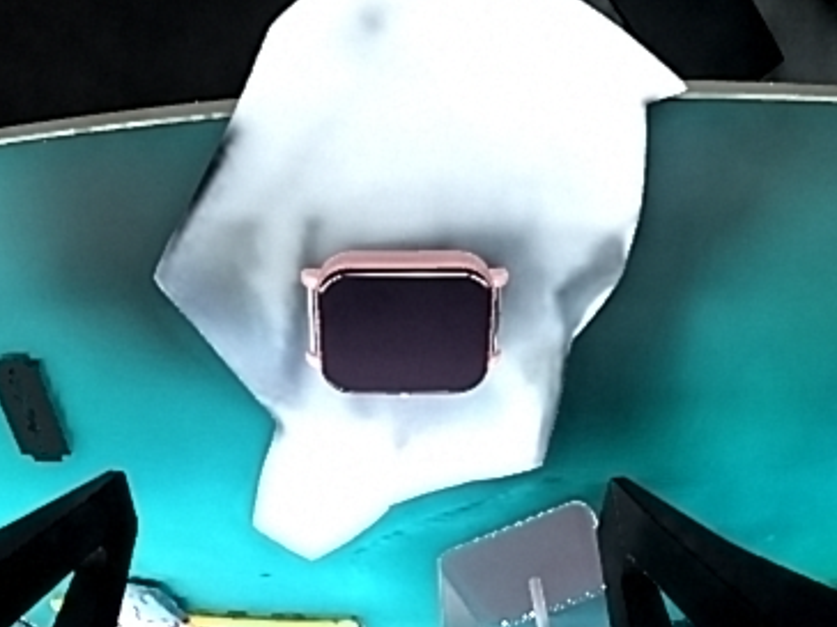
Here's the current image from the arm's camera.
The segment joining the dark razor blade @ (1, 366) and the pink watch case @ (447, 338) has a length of 14.7 cm.
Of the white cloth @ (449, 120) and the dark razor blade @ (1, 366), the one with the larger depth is the dark razor blade.
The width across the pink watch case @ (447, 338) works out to 4.9 cm.
